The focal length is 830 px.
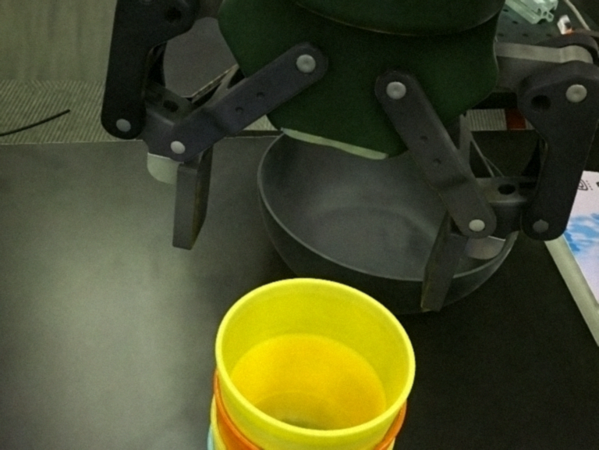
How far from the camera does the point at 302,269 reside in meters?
0.50

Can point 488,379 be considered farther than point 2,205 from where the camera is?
No

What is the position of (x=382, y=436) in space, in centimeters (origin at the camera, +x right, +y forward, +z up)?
(3.2, 31.8, -8.1)

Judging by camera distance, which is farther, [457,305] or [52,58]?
[52,58]

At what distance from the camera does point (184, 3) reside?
23.6 centimetres

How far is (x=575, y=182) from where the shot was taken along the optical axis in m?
0.25

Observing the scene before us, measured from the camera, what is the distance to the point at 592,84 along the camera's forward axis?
8.96 inches

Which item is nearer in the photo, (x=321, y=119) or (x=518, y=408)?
(x=321, y=119)

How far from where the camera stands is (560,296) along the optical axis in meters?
0.57

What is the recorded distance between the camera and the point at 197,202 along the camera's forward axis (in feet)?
0.95

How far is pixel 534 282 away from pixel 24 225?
35.4 cm

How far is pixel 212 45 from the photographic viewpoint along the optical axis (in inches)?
28.75

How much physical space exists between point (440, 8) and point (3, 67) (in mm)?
1992

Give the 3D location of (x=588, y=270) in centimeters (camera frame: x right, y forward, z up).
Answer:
(19.7, 56.4, -3.1)

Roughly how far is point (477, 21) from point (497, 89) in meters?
0.54

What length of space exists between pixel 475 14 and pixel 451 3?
1.0 centimetres

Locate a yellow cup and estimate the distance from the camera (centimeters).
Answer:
(328, 388), 37.6 centimeters

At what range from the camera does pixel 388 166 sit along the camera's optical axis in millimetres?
617
